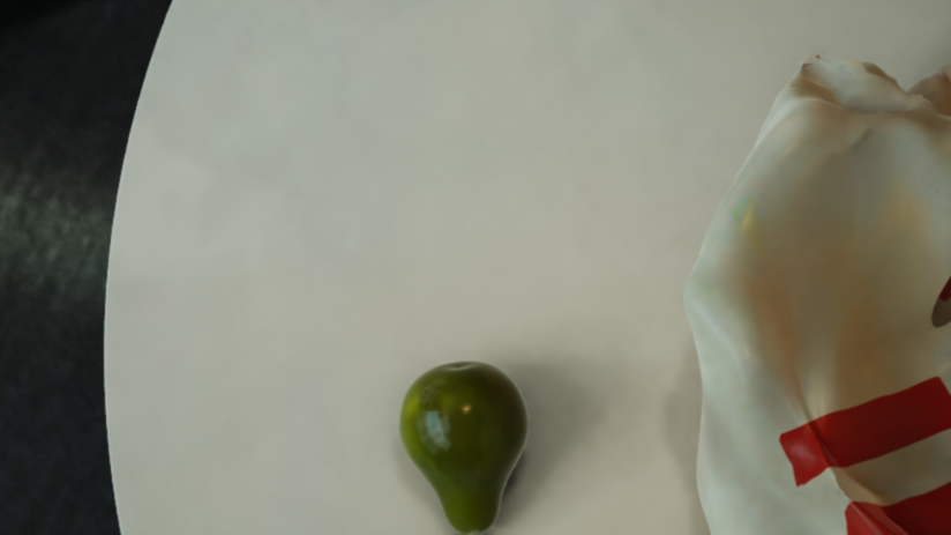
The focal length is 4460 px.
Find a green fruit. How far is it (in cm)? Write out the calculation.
Pixel: (472, 432)
Edge pixels: (430, 369), (504, 488)
Apparent span = √((504 - 430)² + (488 - 369)²) = 140 px
Real span ≈ 6.8 cm
Depth = focal length × real span / apparent span = 4460 × 6.8 / 140 = 216.6 cm
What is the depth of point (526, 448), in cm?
220.5
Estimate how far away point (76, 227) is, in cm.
303.3
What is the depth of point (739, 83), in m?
2.25
